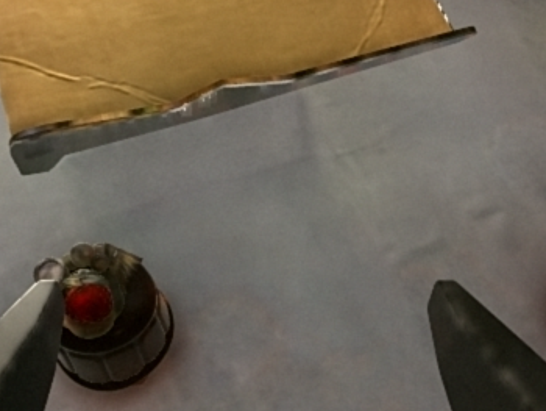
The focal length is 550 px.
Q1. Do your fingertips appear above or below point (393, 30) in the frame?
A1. below

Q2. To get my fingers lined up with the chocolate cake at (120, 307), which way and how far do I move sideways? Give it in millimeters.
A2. left by 51 millimeters

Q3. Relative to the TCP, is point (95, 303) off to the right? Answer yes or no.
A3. no

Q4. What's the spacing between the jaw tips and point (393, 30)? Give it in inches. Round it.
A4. 6 inches

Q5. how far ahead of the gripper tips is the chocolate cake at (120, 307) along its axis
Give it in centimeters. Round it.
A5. 7 centimeters

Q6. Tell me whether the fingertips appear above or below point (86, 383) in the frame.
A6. above

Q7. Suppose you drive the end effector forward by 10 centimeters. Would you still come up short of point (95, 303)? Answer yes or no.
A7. no

